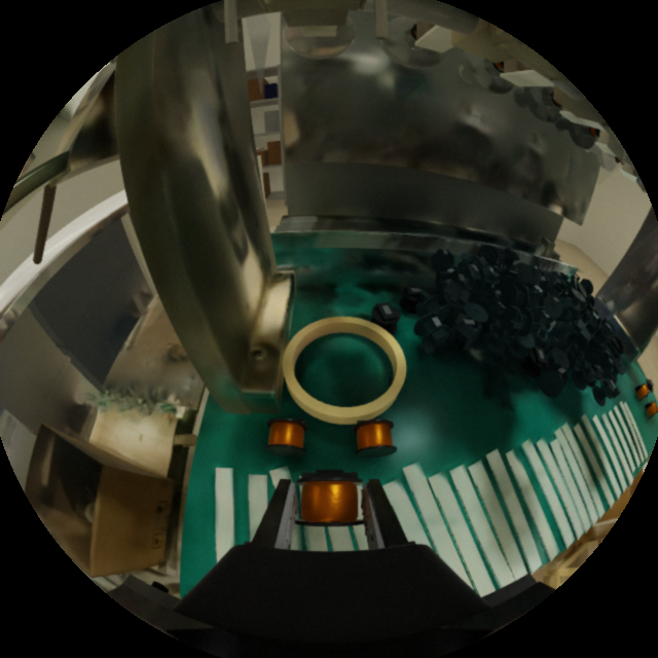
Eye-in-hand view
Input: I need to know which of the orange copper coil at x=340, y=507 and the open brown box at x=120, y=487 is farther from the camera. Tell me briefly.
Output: Probably the open brown box.
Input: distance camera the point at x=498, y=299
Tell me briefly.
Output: It's roughly 23.0 cm from the lens.
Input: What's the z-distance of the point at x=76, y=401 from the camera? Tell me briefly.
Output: Its depth is about 60.9 cm.
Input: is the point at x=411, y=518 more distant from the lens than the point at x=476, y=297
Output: No
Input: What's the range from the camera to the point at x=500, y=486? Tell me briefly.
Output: About 12.0 cm from the camera.
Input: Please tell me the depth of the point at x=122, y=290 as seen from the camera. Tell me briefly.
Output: It's 99.5 cm away.
